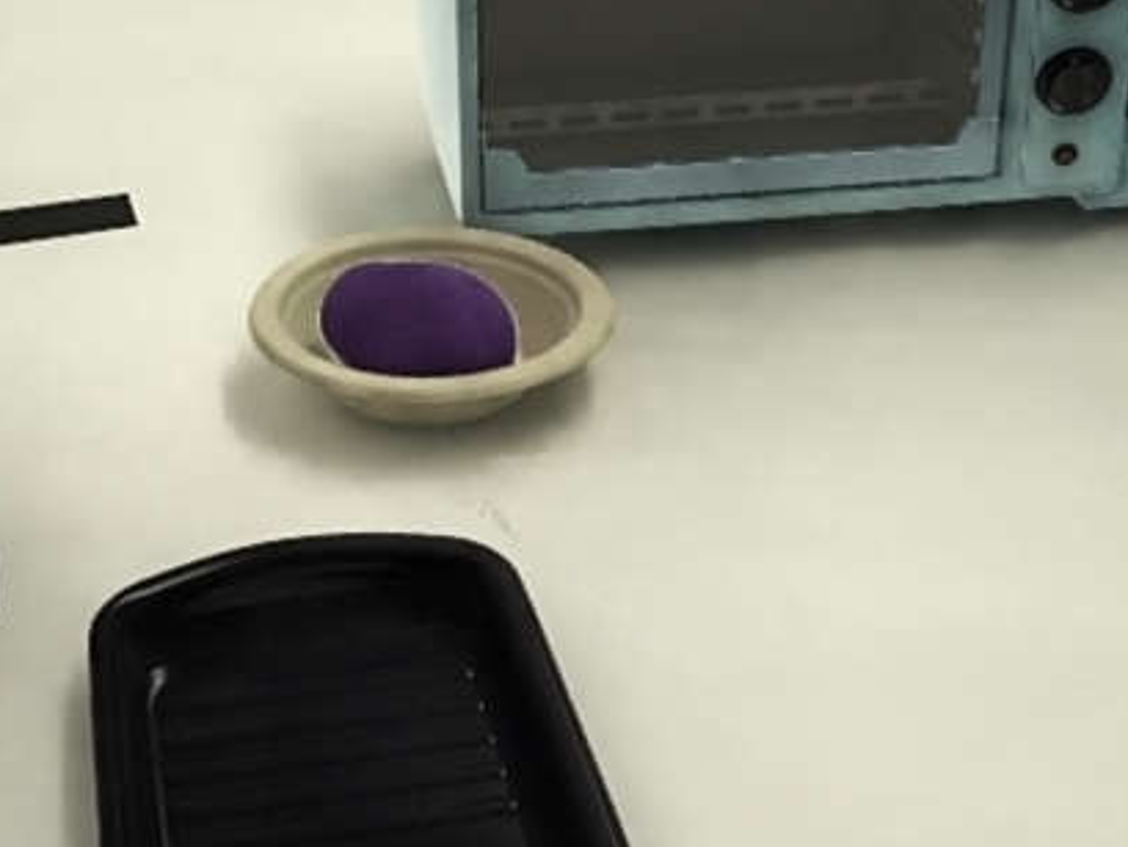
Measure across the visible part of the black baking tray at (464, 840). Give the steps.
Physical span ≈ 15.3 cm
Opposite edges: (99, 833), (603, 783)
Span in pixels = √((603 - 99)² + (833 - 783)²) = 506 px
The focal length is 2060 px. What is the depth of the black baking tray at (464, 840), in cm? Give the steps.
Distance from the camera = focal length · physical span / span in pixels = 2060 · 15.3 / 506 = 62.3 cm
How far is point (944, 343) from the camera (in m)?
0.916
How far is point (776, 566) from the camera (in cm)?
77.2
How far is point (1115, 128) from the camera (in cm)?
97.3
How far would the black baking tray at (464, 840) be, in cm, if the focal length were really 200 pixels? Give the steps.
Distance from the camera = focal length · physical span / span in pixels = 200 · 15.3 / 506 = 6.0 cm
